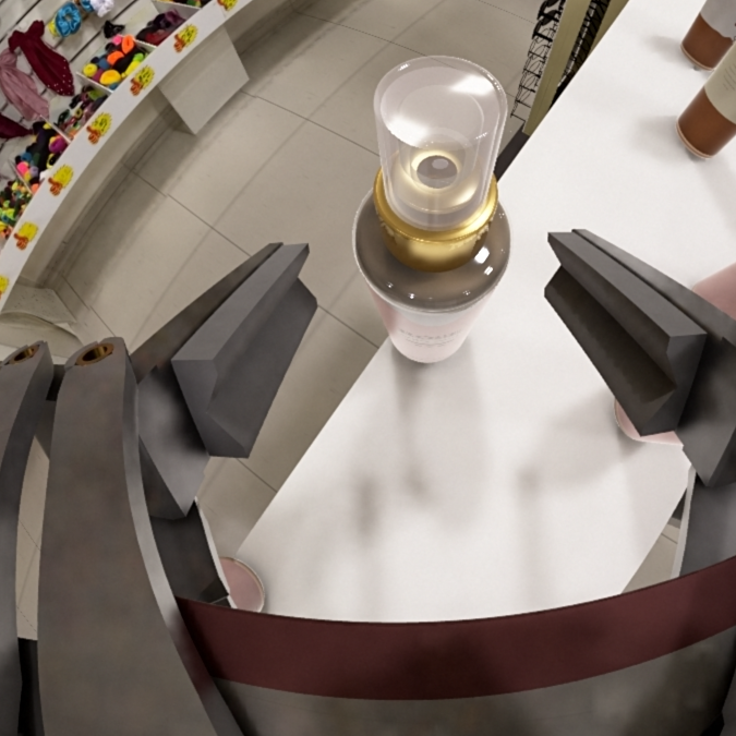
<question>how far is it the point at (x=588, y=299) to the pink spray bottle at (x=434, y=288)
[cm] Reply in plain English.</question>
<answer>Measured in 3D, the distance from the point at (x=588, y=299) to the pink spray bottle at (x=434, y=288) is 3.7 cm.</answer>
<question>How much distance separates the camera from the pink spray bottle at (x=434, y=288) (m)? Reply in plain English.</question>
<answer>The camera sees the pink spray bottle at (x=434, y=288) at a depth of 0.093 m.</answer>
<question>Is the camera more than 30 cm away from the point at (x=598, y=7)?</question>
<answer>Yes</answer>
